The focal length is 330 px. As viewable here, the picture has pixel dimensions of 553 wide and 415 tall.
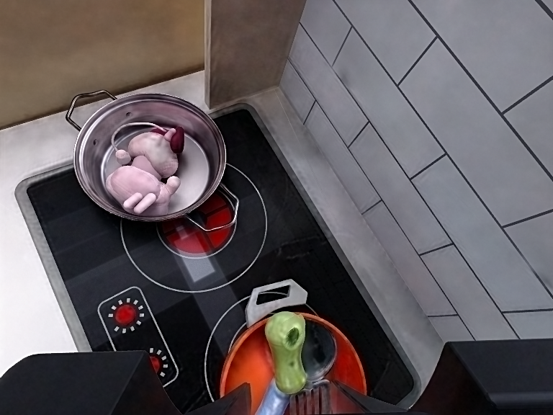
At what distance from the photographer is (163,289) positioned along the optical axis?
0.731 feet

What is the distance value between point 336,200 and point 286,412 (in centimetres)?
15.9

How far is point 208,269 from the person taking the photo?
23.3 cm

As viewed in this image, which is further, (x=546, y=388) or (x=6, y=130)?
(x=6, y=130)

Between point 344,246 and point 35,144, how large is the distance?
9.66 inches

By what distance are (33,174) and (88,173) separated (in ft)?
0.17

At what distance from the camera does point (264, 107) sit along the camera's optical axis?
29.4 cm

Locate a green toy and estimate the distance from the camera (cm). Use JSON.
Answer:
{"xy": [281, 325], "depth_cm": 17.6}

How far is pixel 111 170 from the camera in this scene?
241mm

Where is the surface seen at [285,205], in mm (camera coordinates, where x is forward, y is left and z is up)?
(262, -7, 1)

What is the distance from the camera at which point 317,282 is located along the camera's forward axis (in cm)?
24.6

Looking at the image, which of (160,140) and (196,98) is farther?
(196,98)

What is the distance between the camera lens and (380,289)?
259mm

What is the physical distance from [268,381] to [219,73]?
0.22 meters

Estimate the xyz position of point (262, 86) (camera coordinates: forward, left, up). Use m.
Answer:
(0.290, 0.012, 0.107)

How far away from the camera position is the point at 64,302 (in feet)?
0.68

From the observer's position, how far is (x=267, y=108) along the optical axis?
0.29 m
